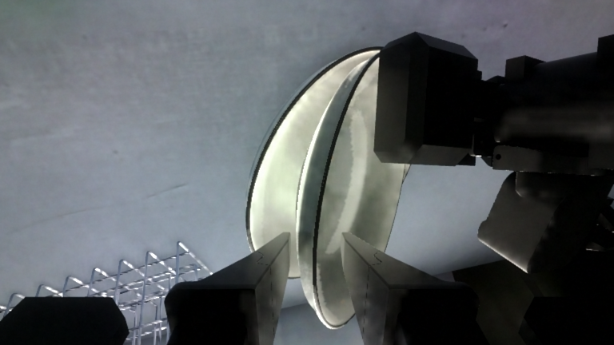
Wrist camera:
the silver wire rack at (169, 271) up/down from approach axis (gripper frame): Down: 0.111 metres.
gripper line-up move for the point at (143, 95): Left: 0.112 metres and up: 0.061 metres.
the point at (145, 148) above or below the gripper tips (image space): Above.
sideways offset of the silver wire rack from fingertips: Left: 0.135 metres.
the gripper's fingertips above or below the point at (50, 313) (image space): Above.
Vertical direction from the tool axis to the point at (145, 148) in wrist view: Up.
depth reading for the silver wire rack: 0.322 metres.
